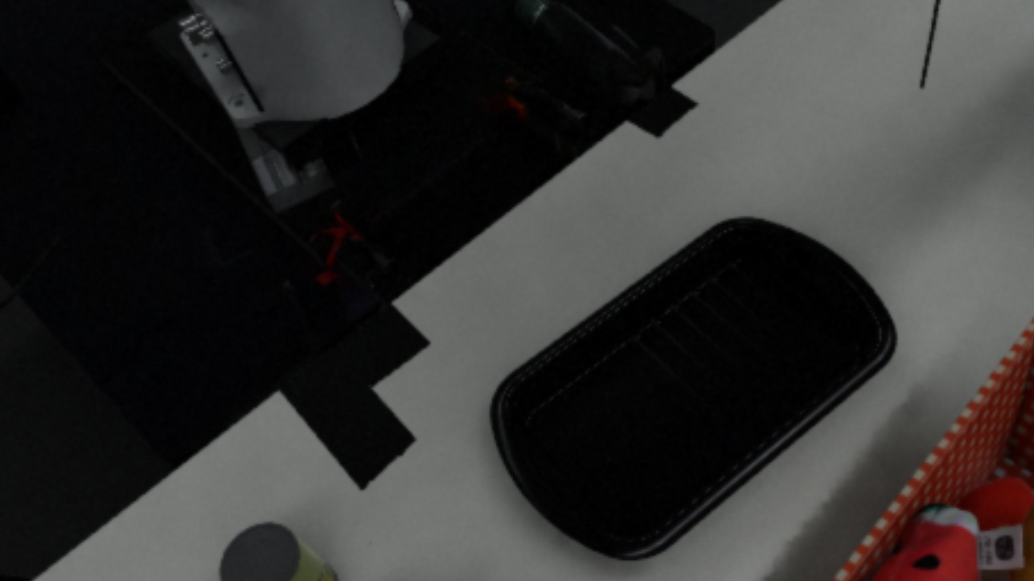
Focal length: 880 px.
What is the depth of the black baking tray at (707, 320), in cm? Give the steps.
Actual size: about 25.8 cm
Edges: (532, 507), (837, 253)
Apparent size = sqrt((837 - 532)^2 + (507 - 253)^2) = 397 px
Distance = focal length * actual size / apparent size = 880 * 25.8 / 397 = 57.2 cm
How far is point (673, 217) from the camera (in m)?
0.65
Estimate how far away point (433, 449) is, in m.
0.57
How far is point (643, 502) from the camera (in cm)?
53.1
